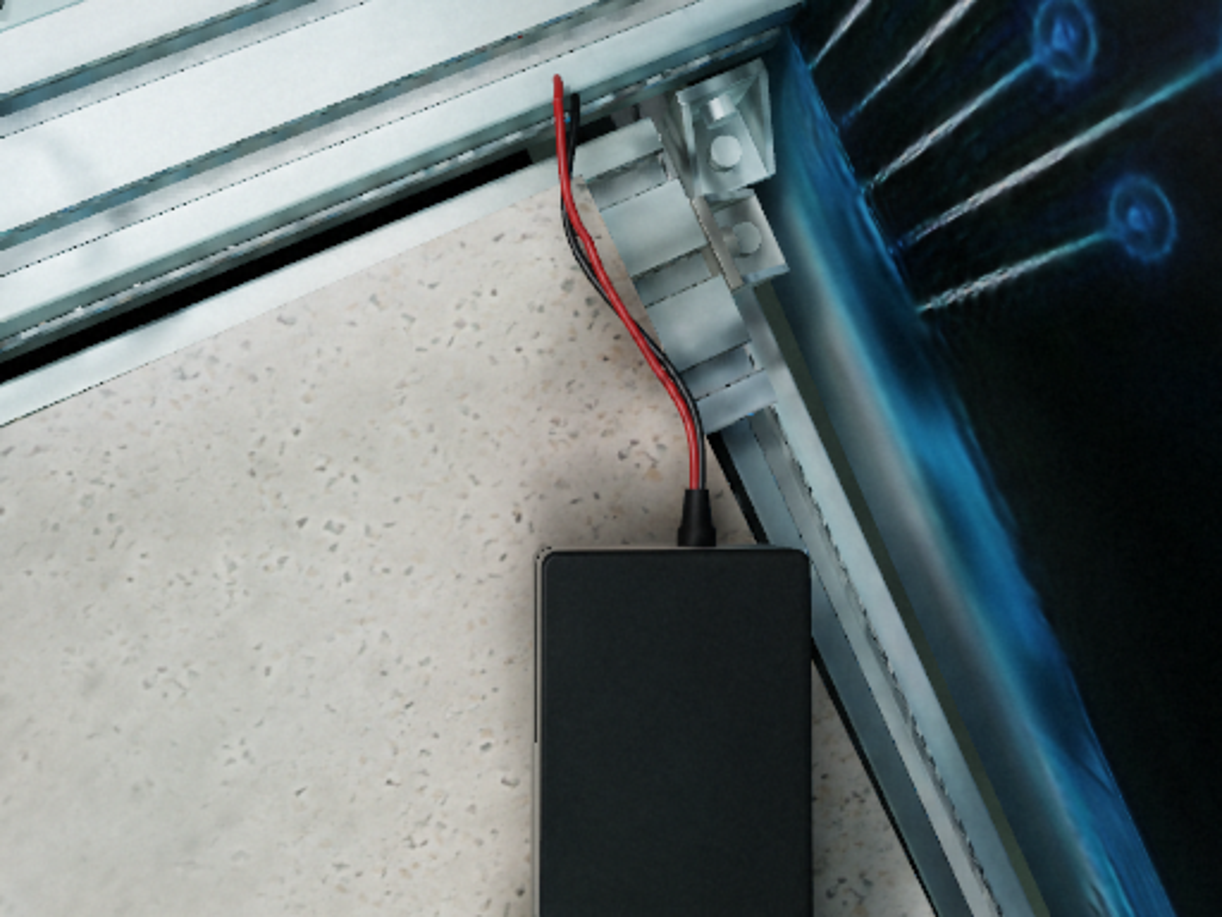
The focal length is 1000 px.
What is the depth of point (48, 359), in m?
0.311
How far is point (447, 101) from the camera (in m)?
0.251
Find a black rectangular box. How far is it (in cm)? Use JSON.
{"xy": [705, 805], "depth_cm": 22.6}
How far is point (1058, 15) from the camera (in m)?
0.184
